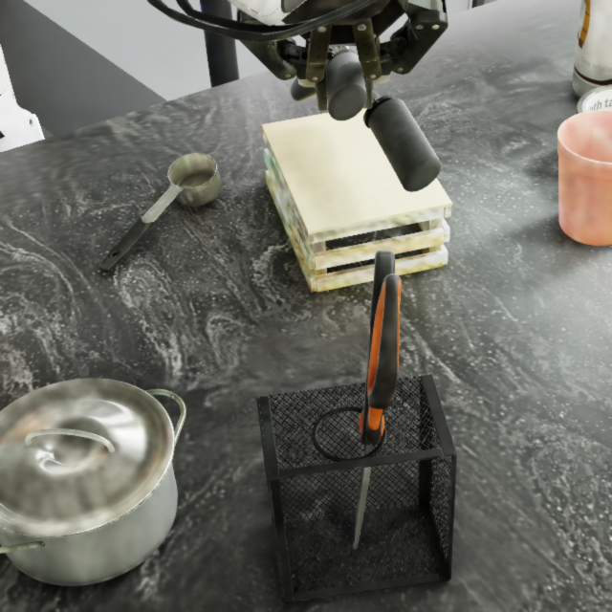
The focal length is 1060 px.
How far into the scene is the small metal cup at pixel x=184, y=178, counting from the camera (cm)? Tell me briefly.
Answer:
Roughly 91.7 centimetres from the viewpoint.
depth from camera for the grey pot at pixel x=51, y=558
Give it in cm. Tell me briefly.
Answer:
Estimated at 59.5 centimetres.
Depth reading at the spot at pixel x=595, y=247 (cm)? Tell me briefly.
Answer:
82.4 centimetres or so.
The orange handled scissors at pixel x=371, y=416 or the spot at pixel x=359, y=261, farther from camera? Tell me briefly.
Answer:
The spot at pixel x=359, y=261 is deeper.
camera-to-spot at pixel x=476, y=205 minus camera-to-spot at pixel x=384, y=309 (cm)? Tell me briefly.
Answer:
41.5 centimetres farther.
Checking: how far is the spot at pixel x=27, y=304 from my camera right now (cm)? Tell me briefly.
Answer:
Somewhere near 81.1 centimetres.
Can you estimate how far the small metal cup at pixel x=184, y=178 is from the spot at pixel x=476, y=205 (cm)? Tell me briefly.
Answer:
That's roughly 25.2 centimetres.
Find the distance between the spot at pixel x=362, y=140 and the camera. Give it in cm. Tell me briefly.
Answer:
Around 85.1 centimetres.
